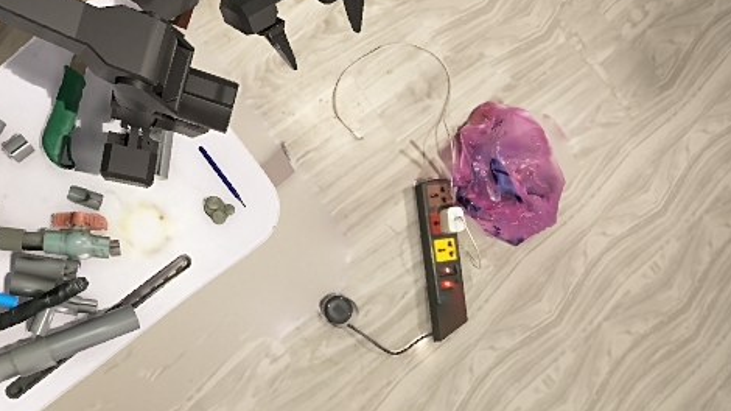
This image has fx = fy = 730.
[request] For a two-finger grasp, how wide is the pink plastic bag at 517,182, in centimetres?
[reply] 22 cm
